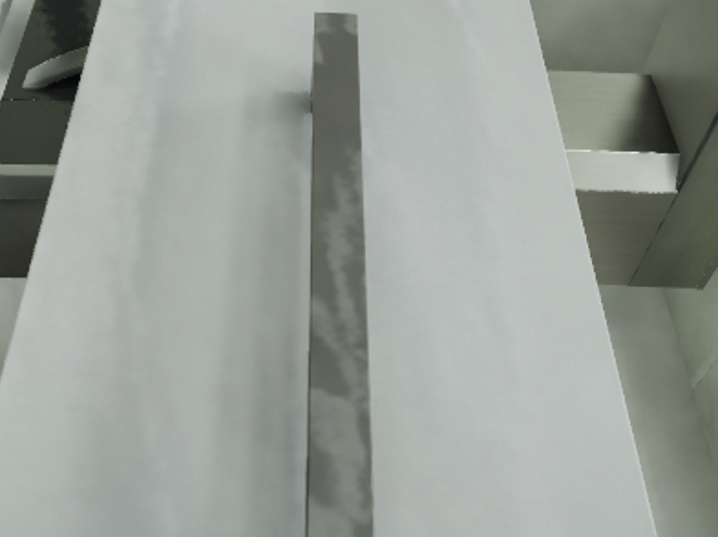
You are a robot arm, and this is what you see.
Prompt: Quick one: depth of the surface at column 684, row 269?
A: 114.7 cm
B: 278.9 cm
C: 73.6 cm
D: 178.9 cm
Response: A: 114.7 cm

Prompt: Could you tell me how far apart the surface at column 684, row 269 and the surface at column 247, row 437 really are?
A: 106.0 cm
B: 173.9 cm
Response: A: 106.0 cm

Prompt: The surface at column 247, row 437 is how far from the camera?
A: 12.6 cm
B: 8.2 cm
C: 19.3 cm
Response: C: 19.3 cm

Prompt: The surface at column 83, row 225 to the surface at column 307, row 63, how far?
A: 5.9 cm
B: 10.0 cm
C: 17.0 cm
Response: B: 10.0 cm

